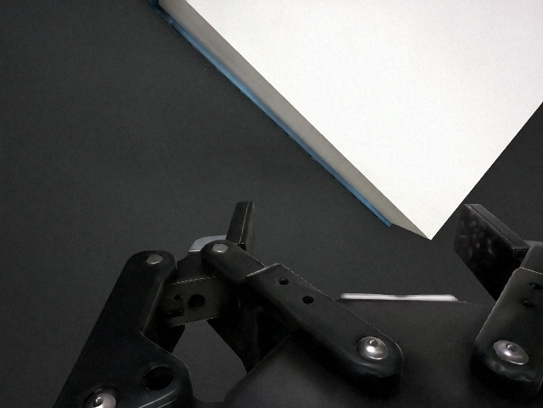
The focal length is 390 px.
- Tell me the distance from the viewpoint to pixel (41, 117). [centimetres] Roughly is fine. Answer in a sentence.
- That's 20 cm.
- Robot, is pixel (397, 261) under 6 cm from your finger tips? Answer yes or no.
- No
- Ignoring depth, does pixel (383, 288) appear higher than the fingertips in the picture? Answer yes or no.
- No.
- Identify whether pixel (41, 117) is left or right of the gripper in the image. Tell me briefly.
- From what I can see, left.
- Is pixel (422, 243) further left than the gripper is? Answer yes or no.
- No
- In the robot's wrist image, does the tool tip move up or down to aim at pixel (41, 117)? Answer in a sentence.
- Go up.
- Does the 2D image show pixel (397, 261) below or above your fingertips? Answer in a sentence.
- Pixel (397, 261) appears below the fingertips in the 2D image.
